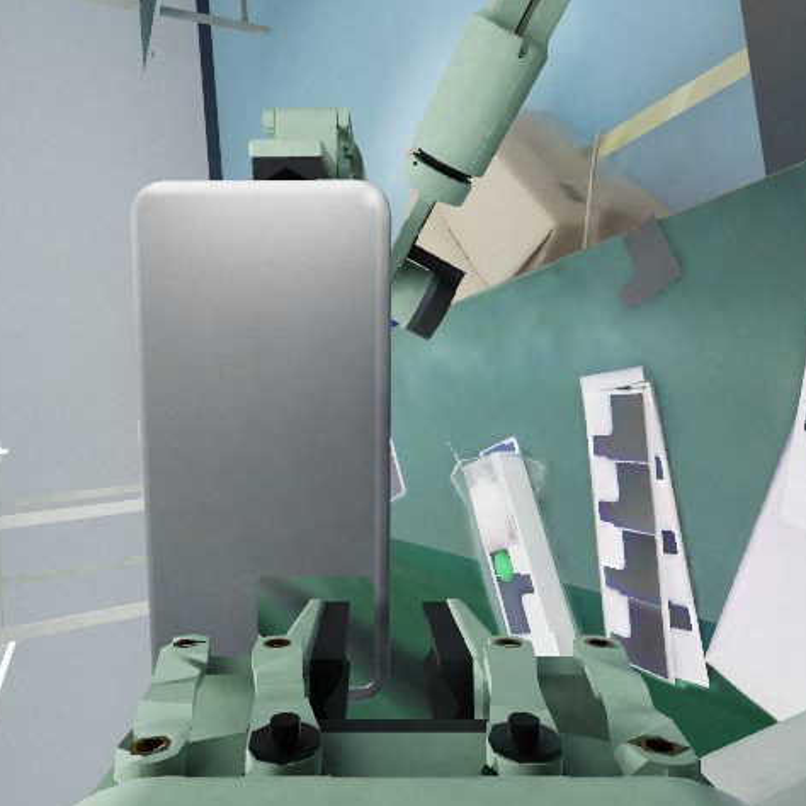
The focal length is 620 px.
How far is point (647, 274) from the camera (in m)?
0.57
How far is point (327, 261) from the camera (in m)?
0.19
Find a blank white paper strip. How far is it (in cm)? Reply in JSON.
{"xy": [779, 585], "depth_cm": 47.8}
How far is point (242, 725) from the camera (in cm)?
12.8
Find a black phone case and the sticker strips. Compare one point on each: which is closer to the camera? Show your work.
Black phone case: at (305, 276), depth ≈ 19.1 cm
Sticker strips: at (619, 548), depth ≈ 61.5 cm
Depths: 19.1 < 61.5
Closer: black phone case
